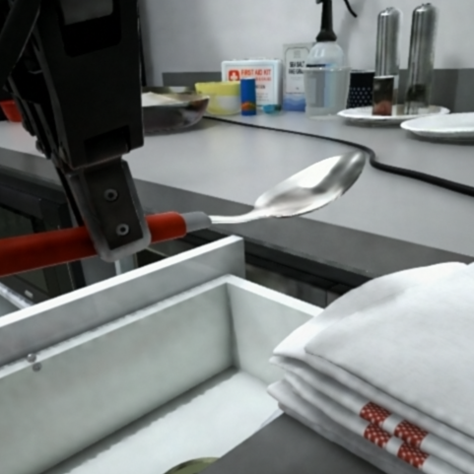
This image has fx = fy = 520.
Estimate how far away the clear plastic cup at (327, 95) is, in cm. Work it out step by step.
Actual size ~ 11.4 cm
Edge pixels: (327, 66), (327, 119)
Size in pixels = 119 - 66 = 53 px
Depth = focal length * actual size / size in pixels = 520 * 11.4 / 53 = 111.8 cm
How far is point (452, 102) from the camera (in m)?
1.142
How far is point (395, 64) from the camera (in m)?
1.097
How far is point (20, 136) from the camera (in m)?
1.174
